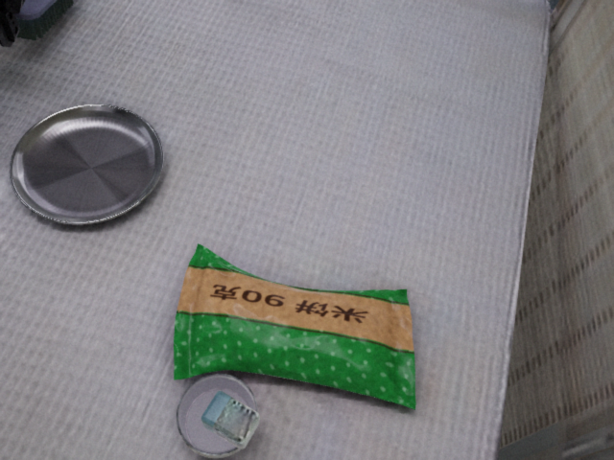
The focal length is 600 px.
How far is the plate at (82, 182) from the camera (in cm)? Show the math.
Physical span ≈ 13.8 cm
Edges: (9, 164), (164, 164)
Span in the image = 164 − 9 = 155 px
Depth = focal length × physical span ÷ span in the image = 600 × 13.8 ÷ 155 = 53.4 cm
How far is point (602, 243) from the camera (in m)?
0.571
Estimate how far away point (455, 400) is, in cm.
48.2
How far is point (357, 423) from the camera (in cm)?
46.7
